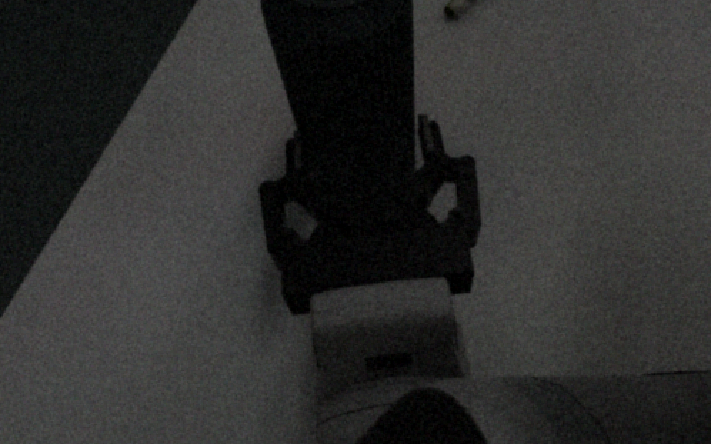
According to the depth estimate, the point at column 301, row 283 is 0.250 m from the camera.
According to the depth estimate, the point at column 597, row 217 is 0.434 m from the camera.
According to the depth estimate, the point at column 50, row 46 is 1.827 m from the camera.
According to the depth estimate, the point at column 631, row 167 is 0.455 m from the camera.
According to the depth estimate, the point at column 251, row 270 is 0.444 m from the camera.
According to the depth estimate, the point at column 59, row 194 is 1.486 m from the camera.
